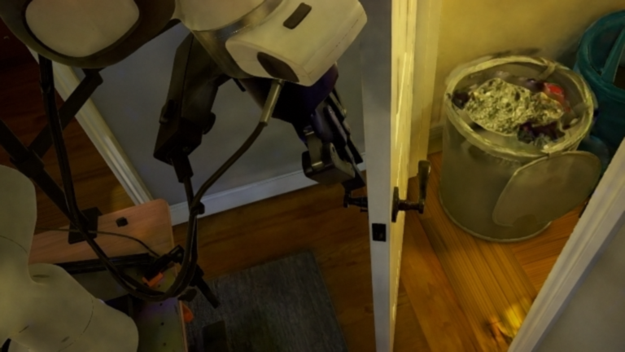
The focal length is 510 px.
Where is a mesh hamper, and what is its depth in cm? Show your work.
Location: (520, 209)
Edge pixels: (520, 55), (520, 240)
Size in the image = 240 - 55 = 185 px
Real size ≈ 64.6 cm
Depth = focal length · real size / size in the image = 510 · 64.6 / 185 = 178.1 cm
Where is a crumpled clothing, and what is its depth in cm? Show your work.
Location: (504, 100)
Edge pixels: (498, 133), (514, 84)
Size in the image = √((514 - 498)² + (133 - 84)²) = 52 px
Real size ≈ 16.8 cm
Depth = focal length · real size / size in the image = 510 · 16.8 / 52 = 164.8 cm
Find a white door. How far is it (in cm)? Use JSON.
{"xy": [390, 187], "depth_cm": 77.1}
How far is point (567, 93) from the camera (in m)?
1.709
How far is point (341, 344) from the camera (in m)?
1.683
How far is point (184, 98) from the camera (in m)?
0.386
